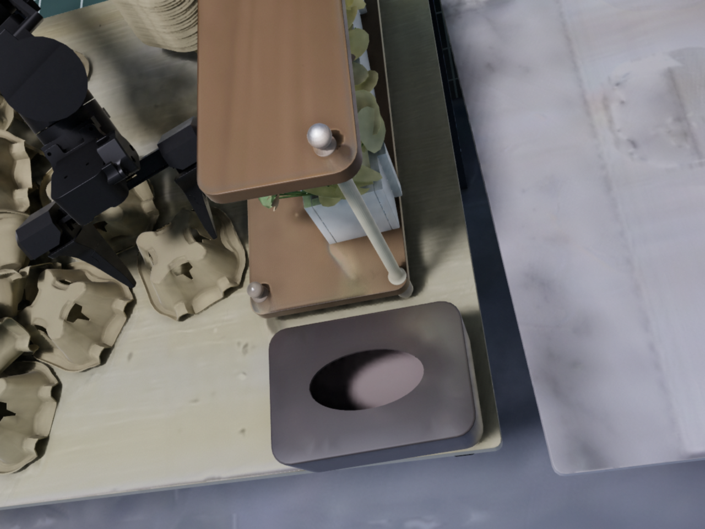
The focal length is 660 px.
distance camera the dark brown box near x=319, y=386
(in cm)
Approximately 58.6 centimetres.
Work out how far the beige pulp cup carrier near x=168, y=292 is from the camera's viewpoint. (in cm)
Approximately 62.5 centimetres.
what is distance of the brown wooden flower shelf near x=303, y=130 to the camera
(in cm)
Approximately 39.5 centimetres.
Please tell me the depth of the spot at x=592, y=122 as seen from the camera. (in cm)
Approximately 61.7 centimetres.
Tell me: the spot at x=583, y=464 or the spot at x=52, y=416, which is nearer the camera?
The spot at x=583, y=464.
